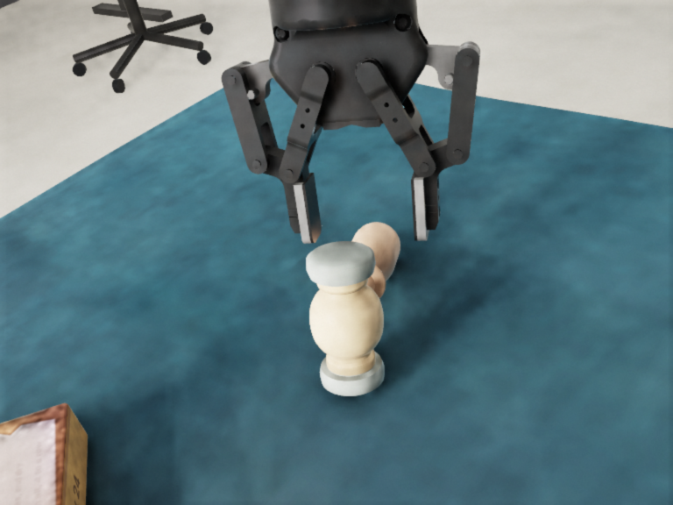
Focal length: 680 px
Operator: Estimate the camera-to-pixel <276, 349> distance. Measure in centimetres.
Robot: 38.4 centimeters
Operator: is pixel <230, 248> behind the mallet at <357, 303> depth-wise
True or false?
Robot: true
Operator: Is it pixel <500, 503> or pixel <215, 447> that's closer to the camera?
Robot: pixel <500, 503>
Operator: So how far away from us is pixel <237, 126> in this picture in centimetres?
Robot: 37.4 centimeters
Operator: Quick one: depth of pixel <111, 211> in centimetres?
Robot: 53.7 centimeters
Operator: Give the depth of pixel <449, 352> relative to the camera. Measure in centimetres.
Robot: 36.0 centimeters
